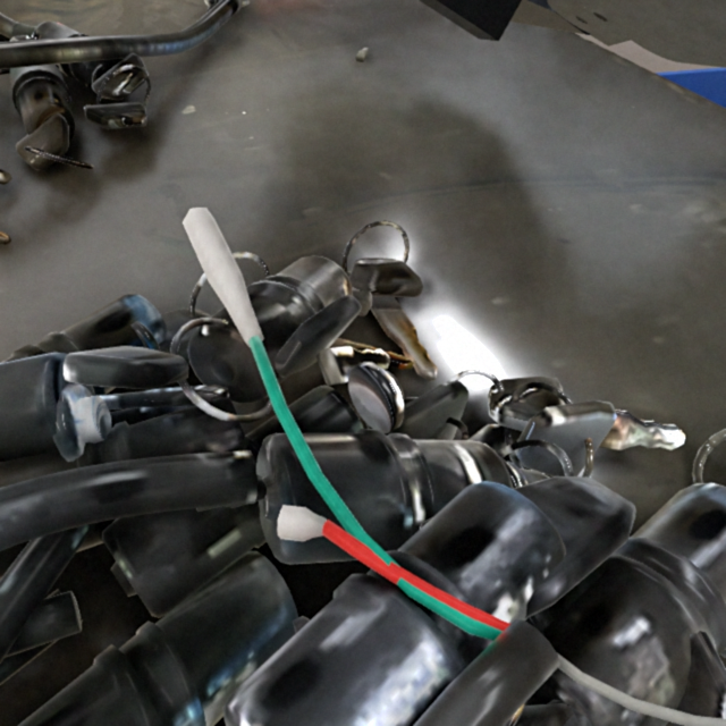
Query: The black switch at (x=66, y=401) — depth? Measure in cm. Just the number.
Result: 14.3
Query: Camera distance of point (x=557, y=267)? Measure in cm. Just the number.
Result: 24.2
Query: What distance is point (x=515, y=25) from the camera at? Measure in cm. Just the number.
Result: 40.3
Query: Tell me how far it is between the black cylindrical component at (x=482, y=682) and the black switch at (x=66, y=401). Measure in cm. Just the number.
Result: 9.8
Query: What is the true 3D distance from point (x=557, y=267) to point (x=458, y=266)? Measure in cm. Just the number.
Result: 3.3
Query: Please compute the straight-line distance between point (x=522, y=525) and point (x=515, y=25). Measure in cm. Just the number.
Result: 36.8
Query: Point (x=359, y=383) vs the black cylindrical component at (x=482, y=682): is the first one farther from the camera? Write 1 for yes and 0 for no.
Result: 1
Query: What's the depth to point (x=458, y=266)? Measure in cm. Just the number.
Result: 24.3
